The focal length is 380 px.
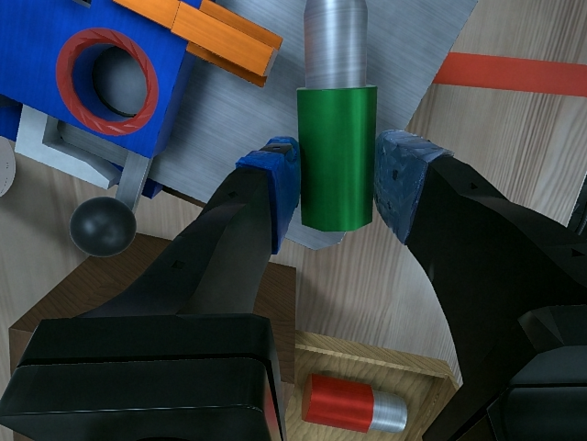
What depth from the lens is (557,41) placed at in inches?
9.87

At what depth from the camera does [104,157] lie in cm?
15.0

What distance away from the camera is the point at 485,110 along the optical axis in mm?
267

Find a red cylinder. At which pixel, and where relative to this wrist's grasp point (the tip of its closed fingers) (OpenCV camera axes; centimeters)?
(361, 402), offset (3.0, 13.9, 11.4)

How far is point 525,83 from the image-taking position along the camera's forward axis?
26.0 centimetres

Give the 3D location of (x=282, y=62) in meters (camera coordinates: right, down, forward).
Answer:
(-0.004, -0.056, 0.136)

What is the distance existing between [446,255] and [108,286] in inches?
8.26

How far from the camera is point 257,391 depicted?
4.1 cm

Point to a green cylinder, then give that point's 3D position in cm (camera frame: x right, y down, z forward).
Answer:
(334, 86), at (1.1, -3.5, 10.1)

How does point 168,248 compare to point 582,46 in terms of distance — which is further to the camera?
point 582,46

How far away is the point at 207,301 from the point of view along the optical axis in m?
0.060

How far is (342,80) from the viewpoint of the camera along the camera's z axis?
0.328ft

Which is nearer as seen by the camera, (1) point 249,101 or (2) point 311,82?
(2) point 311,82

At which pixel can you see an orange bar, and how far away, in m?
[212, 39], 0.099 m

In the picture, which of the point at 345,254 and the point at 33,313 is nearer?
the point at 33,313

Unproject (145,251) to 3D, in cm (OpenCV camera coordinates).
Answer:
(-10.9, 2.3, 28.1)

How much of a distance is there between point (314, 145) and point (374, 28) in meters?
0.057

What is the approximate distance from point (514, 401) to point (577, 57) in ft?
0.948

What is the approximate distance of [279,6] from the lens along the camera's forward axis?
130 mm

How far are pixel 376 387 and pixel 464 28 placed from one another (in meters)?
0.244
